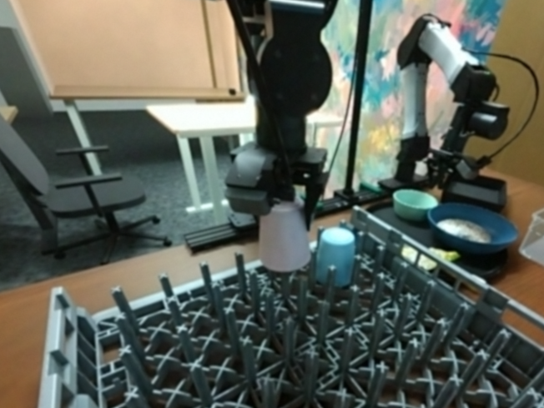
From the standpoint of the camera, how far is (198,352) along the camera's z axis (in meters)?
0.378

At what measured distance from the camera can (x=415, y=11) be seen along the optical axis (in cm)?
138.5

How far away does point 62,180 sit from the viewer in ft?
5.150

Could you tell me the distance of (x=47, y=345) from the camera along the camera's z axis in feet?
0.977

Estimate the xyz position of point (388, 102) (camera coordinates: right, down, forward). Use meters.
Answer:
(0.728, -0.577, 1.615)

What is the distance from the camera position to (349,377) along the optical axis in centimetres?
29.7

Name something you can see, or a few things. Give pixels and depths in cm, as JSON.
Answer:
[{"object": "light green bowl", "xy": [415, 212], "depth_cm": 65.4}, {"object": "blue bowl", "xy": [496, 226], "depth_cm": 57.9}]

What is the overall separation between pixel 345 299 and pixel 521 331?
0.985ft

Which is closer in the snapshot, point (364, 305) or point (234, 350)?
point (234, 350)

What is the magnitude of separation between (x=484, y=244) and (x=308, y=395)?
0.477 metres

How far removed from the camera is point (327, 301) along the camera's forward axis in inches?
16.25

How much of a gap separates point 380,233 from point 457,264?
19.0 cm

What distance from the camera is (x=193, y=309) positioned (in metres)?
0.454

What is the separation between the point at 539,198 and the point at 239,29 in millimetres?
1163

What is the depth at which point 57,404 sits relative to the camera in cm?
24.4

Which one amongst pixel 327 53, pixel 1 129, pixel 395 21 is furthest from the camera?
pixel 1 129

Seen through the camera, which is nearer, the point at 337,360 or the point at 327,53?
the point at 327,53

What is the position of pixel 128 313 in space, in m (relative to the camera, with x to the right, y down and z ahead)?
(-0.182, 0.155, 0.390)
